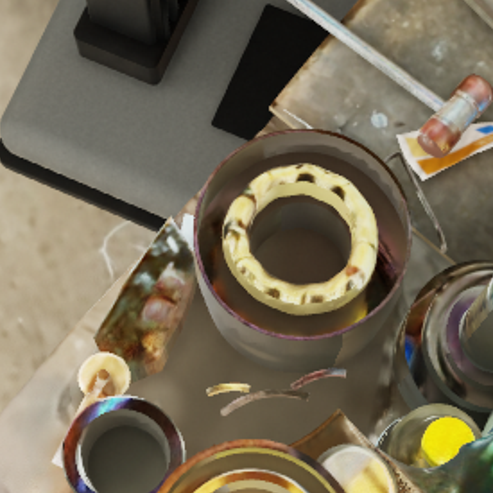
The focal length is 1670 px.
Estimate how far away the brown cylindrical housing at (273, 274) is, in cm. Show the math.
True size ≈ 19.9 cm
Edge pixels: (197, 203), (357, 353)
Apparent size = √((357 - 197)² + (353 - 203)²) = 219 px
Distance = focal length × true size / apparent size = 1670 × 19.9 / 219 = 151.7 cm
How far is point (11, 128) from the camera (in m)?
2.384
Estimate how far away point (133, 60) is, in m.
2.308
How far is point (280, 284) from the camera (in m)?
1.404
